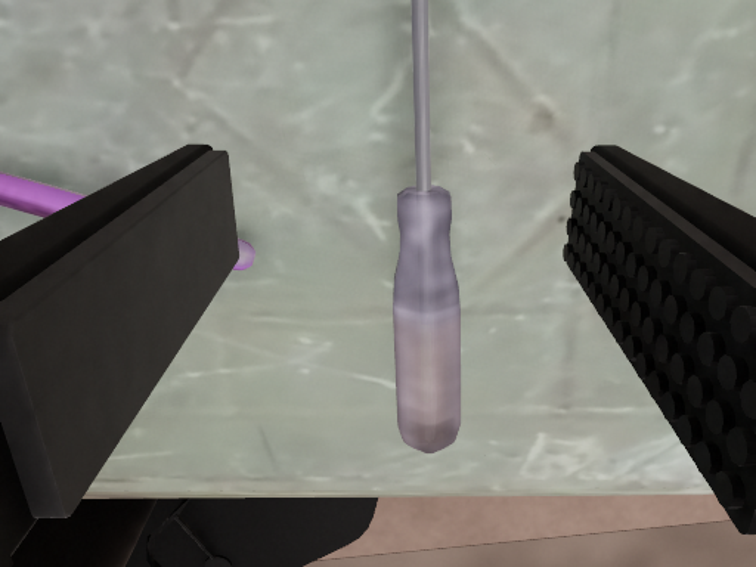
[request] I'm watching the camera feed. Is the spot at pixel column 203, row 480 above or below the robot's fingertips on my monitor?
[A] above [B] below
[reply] B
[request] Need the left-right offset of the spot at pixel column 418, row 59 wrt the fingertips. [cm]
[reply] Right: 0.4 cm
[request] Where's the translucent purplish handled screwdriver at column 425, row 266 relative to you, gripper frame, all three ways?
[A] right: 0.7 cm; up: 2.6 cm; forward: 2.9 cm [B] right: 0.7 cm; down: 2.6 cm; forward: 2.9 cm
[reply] B
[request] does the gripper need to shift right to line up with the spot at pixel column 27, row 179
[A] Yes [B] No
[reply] B
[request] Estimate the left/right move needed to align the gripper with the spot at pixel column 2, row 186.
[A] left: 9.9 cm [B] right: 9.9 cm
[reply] A
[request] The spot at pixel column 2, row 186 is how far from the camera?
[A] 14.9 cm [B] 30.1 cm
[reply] A
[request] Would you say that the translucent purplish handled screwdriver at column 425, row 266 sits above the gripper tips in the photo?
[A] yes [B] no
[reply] B
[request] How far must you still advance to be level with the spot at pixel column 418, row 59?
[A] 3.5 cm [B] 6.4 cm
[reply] A
